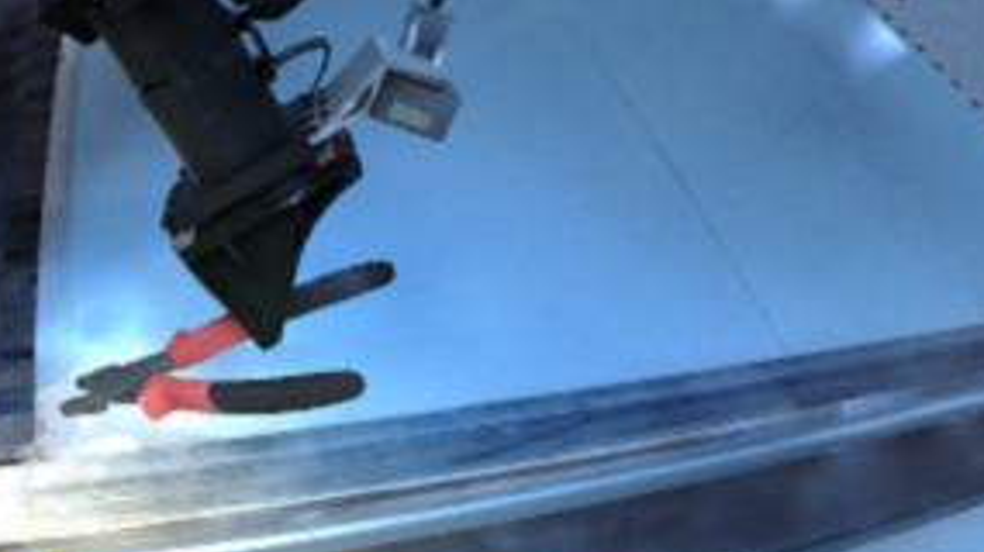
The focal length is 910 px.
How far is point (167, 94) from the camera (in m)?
0.39
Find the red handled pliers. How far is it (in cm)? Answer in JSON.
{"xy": [136, 374], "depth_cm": 45.9}
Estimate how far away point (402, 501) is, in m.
0.59
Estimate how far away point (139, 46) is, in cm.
37.1
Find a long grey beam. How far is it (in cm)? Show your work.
Pixel: (498, 432)
Edges: (522, 397), (535, 482)
Size in pixels = sqrt((535 - 522)**2 + (482 - 397)**2) = 86 px
True size ~ 6.2 cm
Depth = focal length * true size / size in pixels = 910 * 6.2 / 86 = 65.6 cm
